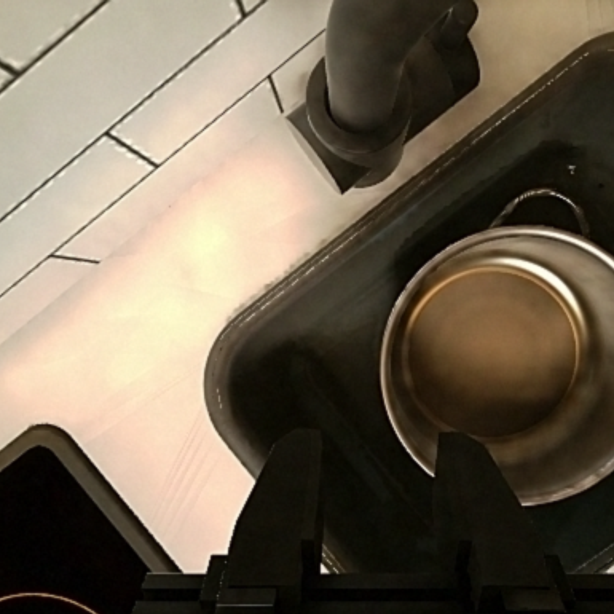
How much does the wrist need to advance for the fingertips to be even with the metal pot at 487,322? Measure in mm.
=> 137
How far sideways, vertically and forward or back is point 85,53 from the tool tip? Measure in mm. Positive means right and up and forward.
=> (-65, 95, 26)
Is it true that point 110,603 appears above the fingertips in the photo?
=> no
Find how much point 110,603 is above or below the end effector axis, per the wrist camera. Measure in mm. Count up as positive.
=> -115
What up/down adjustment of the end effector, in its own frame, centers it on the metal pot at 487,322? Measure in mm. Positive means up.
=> -33
